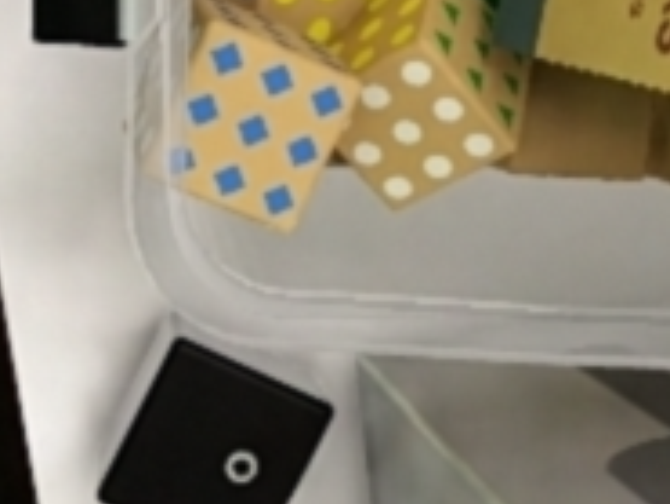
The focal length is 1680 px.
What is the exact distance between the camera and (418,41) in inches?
21.82

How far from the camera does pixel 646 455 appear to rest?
55.8 centimetres

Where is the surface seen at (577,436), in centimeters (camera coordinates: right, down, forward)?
(8.4, 6.4, 58.7)

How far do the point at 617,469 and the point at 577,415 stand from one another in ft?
0.222

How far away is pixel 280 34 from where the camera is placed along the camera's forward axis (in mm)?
556

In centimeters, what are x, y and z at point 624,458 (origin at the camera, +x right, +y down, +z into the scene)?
(9.4, 6.8, 55.7)

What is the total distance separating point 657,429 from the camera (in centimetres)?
58.4

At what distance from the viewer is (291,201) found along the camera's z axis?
0.546 metres

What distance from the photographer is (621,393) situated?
63.5cm

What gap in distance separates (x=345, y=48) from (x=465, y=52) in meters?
0.044

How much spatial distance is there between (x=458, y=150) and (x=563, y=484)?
4.73 inches

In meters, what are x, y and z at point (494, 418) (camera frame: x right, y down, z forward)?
(0.058, 0.061, 0.621)

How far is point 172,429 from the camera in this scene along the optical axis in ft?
2.212

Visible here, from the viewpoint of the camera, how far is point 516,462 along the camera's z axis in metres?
0.567

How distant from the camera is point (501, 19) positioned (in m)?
0.563
